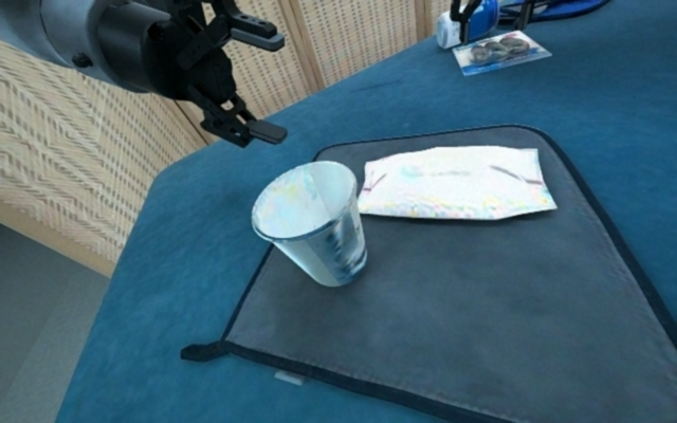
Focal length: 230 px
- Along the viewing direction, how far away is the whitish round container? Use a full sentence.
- The whitish round container appears at a camera distance of 0.214 m.
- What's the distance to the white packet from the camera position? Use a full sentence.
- The camera depth at the white packet is 0.232 m.
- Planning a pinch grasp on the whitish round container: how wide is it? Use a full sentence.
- In reality, the whitish round container is 0.099 m wide.
